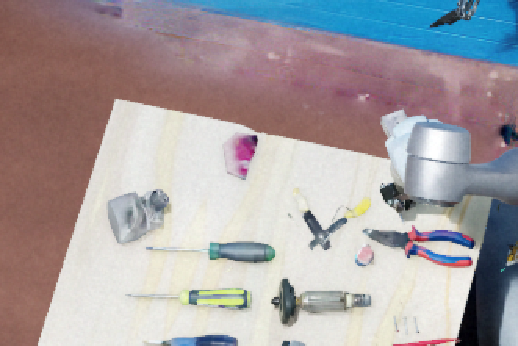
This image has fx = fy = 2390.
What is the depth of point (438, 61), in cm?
488.3
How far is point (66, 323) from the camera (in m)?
4.066
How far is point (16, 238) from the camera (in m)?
4.710
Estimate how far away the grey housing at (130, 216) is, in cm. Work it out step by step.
True size ≈ 10.6 cm
Endpoints: (109, 224), (167, 204)
Apparent size = sqrt((167 - 109)^2 + (224 - 204)^2) = 61 px
Distance = focal length * true size / apparent size = 2390 * 10.6 / 61 = 415.3 cm
